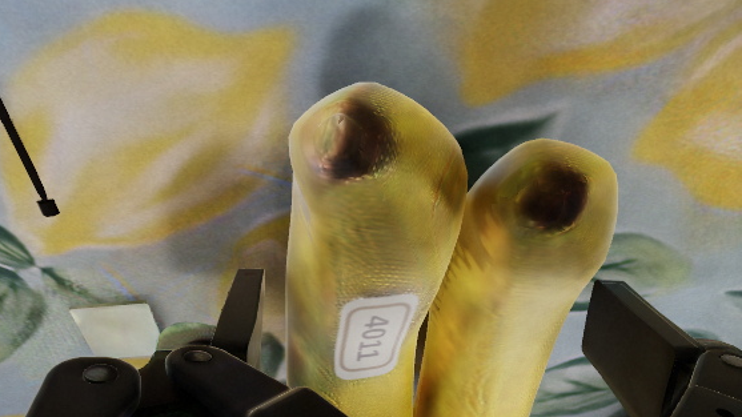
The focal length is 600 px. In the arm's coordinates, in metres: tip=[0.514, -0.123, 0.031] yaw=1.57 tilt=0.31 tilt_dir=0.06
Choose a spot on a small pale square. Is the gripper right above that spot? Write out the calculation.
Small pale square: at (117, 319)
Where the gripper would land: (416, 269)
Error right in the image ≈ -0.090 m
Error up in the image ≈ -0.018 m
Image right, in the arm's axes = (cos(yaw), sin(yaw)) = (cos(1.57), sin(1.57)) = (0.001, 1.000)
Image up, in the arm's axes = (-sin(yaw), cos(yaw)) = (-1.000, 0.001)
Move = error right · image right + error up · image up = -0.090 · (0.001, 1.000) + (-0.018) · (-1.000, 0.001) = (0.018, -0.090) m
New position = tip + move = (0.514, -0.123) + (0.018, -0.090) = (0.532, -0.213) m
Length of the move = √(0.018² + (-0.090)²) = 0.092 m
Lined up (within 0.02 m)? 0.092 ≥ 0.02, so no
